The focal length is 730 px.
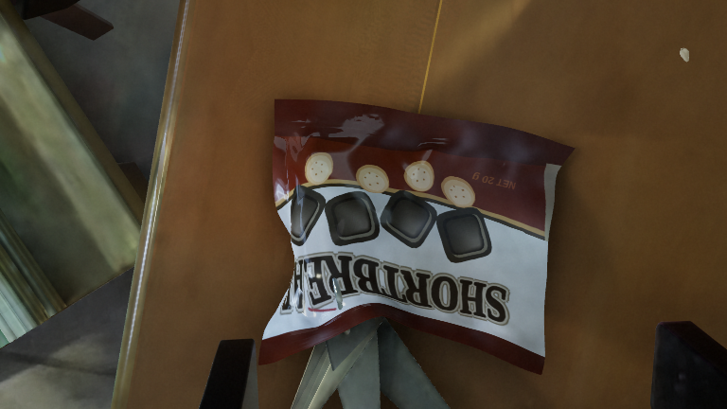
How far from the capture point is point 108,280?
35.4cm

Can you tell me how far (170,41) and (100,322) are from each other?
44.5 cm

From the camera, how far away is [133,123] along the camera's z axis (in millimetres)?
1113

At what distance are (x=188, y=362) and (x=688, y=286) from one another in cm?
17.9

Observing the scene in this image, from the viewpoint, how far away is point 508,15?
25.1cm

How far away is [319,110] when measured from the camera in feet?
0.807

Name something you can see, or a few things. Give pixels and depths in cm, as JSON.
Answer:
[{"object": "snack wrapper", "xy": [380, 189], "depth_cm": 22.9}]

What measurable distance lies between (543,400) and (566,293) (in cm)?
3.9

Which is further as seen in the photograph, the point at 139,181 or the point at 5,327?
the point at 139,181

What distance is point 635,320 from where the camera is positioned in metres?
0.262

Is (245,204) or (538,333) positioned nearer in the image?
(538,333)

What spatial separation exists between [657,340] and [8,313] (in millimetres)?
265

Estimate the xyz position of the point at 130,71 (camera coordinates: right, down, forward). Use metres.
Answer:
(-0.352, -0.201, 1.107)

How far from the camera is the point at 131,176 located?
397 millimetres

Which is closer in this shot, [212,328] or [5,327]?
[212,328]

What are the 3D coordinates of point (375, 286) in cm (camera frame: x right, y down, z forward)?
(0.4, 2.4, 21.7)

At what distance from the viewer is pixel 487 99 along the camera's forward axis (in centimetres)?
25.3

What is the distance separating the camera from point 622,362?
26.3 centimetres
